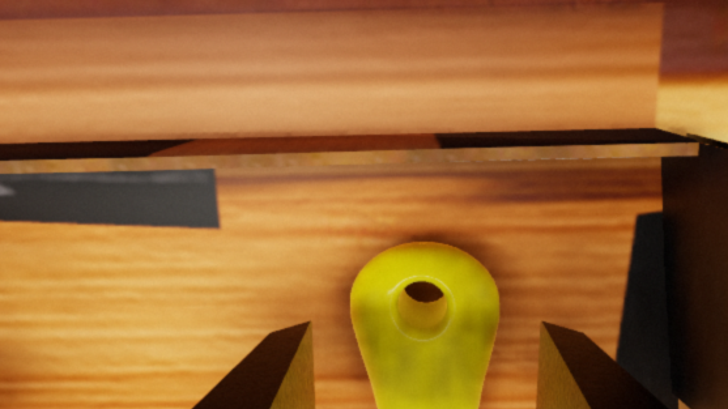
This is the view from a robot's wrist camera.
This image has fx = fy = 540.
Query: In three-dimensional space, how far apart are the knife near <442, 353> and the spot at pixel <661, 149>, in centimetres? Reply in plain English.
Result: The real-world distance between the knife near <442, 353> and the spot at pixel <661, 149> is approximately 6 centimeters.
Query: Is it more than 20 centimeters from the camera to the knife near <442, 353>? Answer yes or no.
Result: No.
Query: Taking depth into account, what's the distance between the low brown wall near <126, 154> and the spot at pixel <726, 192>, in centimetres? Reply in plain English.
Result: From the low brown wall near <126, 154> to the spot at pixel <726, 192> it is 11 centimeters.
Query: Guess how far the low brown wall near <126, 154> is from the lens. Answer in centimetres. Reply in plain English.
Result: Seen from the camera, the low brown wall near <126, 154> lies at a depth of 10 centimeters.
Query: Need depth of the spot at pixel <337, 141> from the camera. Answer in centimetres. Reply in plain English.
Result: The distance from the camera to the spot at pixel <337, 141> comes out to 11 centimeters.
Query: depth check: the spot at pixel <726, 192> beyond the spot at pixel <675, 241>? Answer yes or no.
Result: No.
